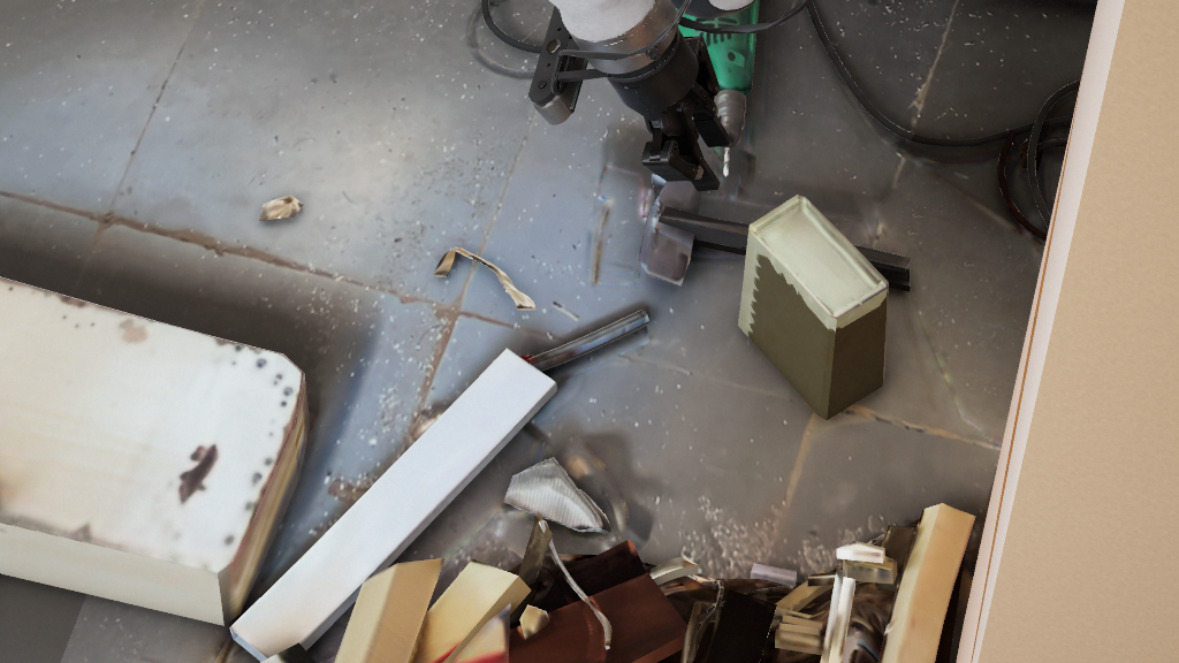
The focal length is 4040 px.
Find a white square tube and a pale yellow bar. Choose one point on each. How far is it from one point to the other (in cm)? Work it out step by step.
White square tube: at (500, 406), depth ≈ 355.7 cm
Pale yellow bar: at (481, 594), depth ≈ 344.6 cm
Difference across the image ≈ 15.9 cm
Depth difference = 355.7 - 344.6 = 11.1 cm
Distance = sqrt(difference across the image^2 + depth difference^2) = sqrt(15.9^2 + 11.1^2) = 19.4 cm
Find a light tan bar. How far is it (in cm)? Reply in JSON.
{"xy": [387, 593], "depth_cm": 344.2}
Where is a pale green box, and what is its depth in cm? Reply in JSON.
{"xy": [834, 290], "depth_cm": 349.5}
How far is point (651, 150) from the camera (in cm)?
348.6
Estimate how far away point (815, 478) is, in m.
3.579
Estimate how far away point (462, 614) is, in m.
3.438
